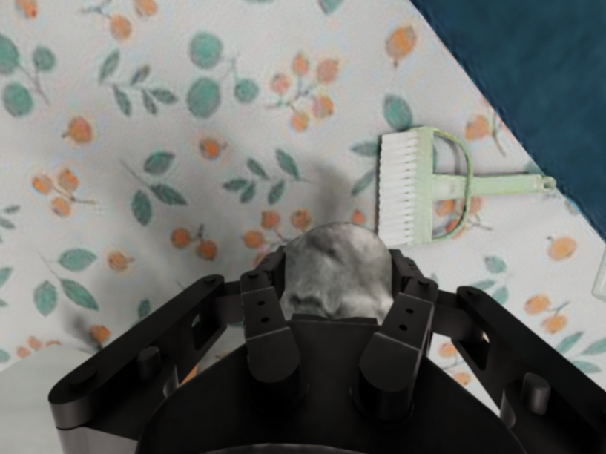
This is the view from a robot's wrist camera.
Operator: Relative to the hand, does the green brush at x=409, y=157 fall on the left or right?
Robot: right
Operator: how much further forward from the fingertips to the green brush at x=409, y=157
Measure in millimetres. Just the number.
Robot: 60
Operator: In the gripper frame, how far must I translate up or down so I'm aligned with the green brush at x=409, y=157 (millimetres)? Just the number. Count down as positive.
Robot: -66
